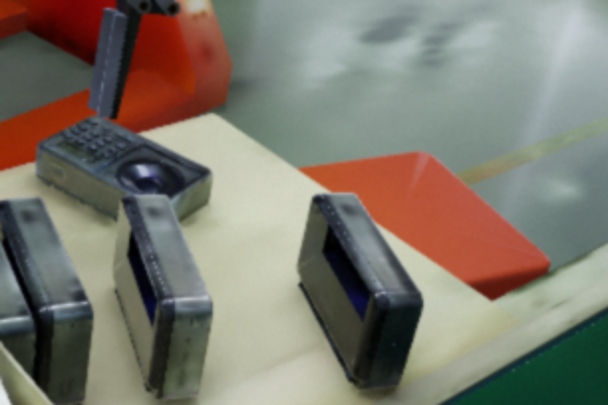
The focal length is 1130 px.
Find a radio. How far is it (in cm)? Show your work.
Position in the image: (167, 366)
Endpoints: (132, 194), (194, 396)
Apparent size = sqrt((194 - 132)**2 + (396 - 194)**2) = 211 px
True size ~ 12.4 cm
Distance from the camera = focal length * true size / apparent size = 1130 * 12.4 / 211 = 66.4 cm
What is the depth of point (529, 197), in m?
2.420
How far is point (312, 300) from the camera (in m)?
0.702
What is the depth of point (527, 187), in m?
2.455
